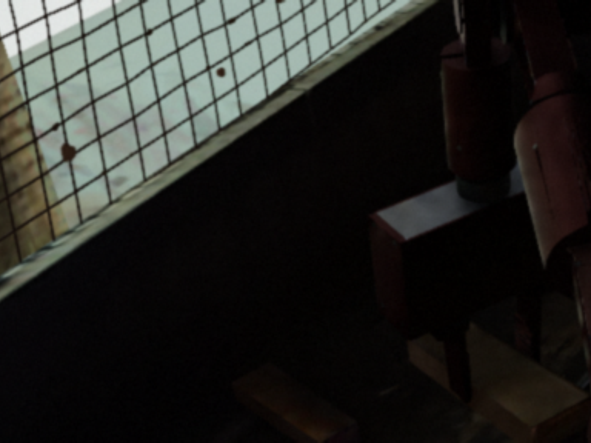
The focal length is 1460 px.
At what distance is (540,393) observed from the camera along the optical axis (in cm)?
104.2

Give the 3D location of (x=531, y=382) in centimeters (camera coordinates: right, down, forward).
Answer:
(17.1, 11.7, 105.7)

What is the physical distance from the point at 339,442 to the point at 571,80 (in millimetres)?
480

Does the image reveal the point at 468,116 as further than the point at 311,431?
No

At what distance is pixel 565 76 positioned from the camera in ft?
2.70

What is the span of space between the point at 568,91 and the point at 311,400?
51.6cm

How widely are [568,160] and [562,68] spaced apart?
0.314 feet

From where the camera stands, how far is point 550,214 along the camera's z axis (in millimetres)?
757

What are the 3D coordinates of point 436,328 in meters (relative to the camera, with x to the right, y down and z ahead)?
(0.098, 0.074, 1.009)

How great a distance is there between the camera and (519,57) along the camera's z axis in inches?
35.66

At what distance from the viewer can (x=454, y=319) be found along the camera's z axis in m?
1.01

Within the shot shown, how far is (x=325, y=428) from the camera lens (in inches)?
47.71

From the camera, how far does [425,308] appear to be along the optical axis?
39.20 inches

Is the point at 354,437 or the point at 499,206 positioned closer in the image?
the point at 499,206

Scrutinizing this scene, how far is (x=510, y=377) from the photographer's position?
1069 mm

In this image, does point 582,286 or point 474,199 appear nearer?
point 582,286

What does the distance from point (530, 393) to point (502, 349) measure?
0.07 m

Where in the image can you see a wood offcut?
[287, 393]
